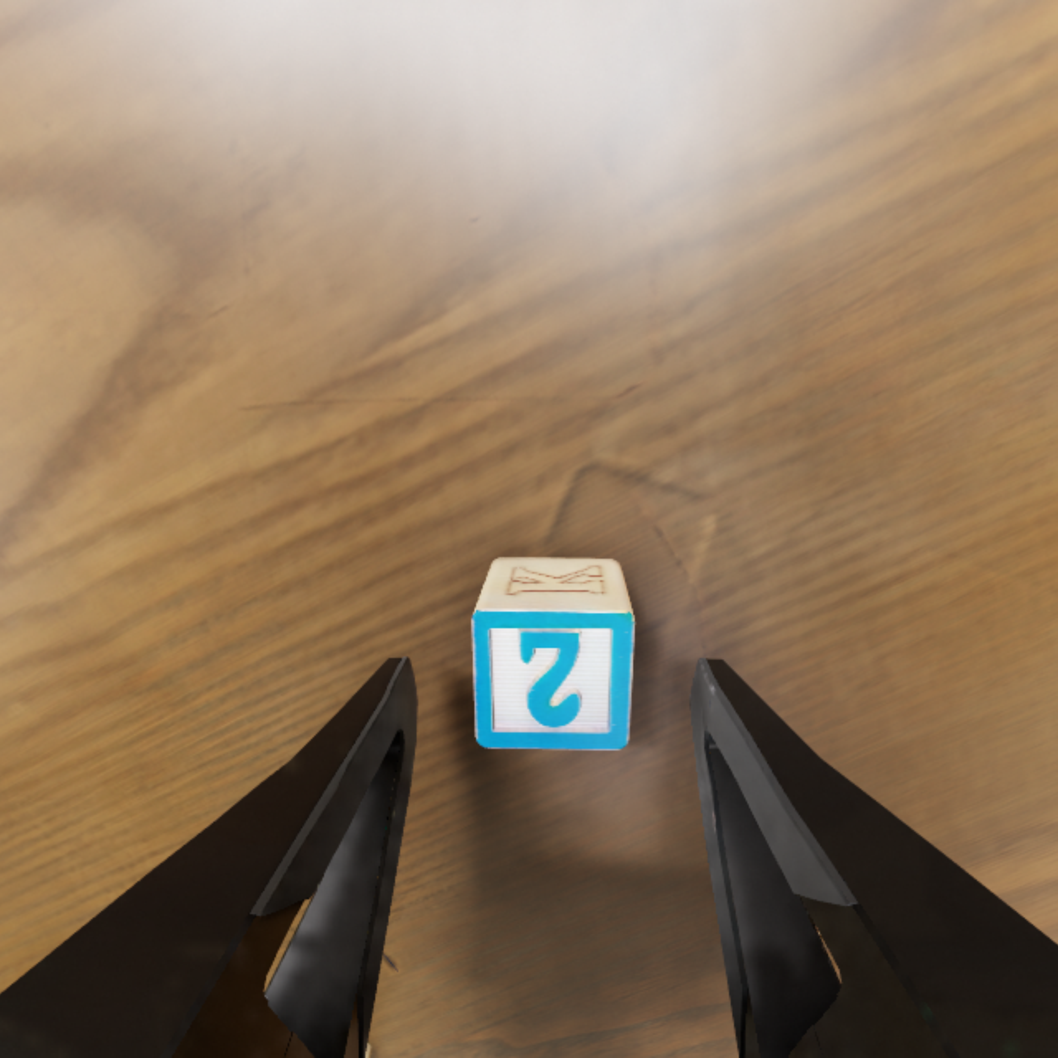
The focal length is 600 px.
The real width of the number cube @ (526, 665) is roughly 30mm.
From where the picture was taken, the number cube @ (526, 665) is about 113mm away.
